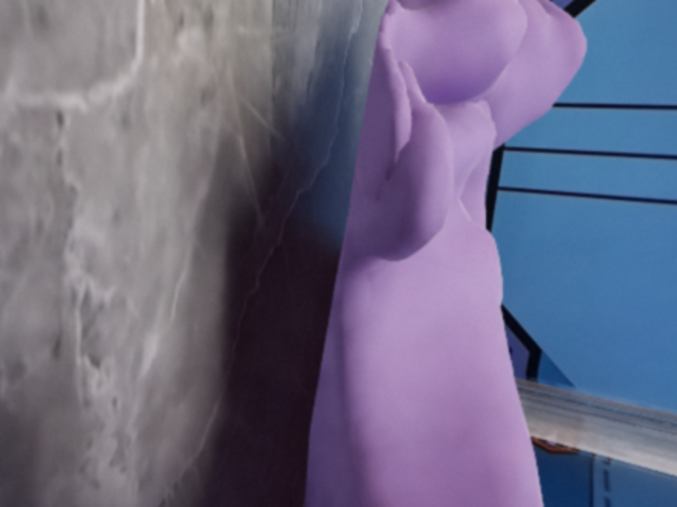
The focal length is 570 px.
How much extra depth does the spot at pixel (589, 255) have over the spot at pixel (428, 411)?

around 42.6 cm

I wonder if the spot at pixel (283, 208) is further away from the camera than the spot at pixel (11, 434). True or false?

true

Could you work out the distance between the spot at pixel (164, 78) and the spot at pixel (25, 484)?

around 9.2 cm

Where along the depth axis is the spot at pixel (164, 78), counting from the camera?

around 12.9 cm

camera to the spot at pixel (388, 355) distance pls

around 10.5 cm

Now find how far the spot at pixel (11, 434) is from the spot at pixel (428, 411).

around 7.9 cm

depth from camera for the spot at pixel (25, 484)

around 10.4 cm

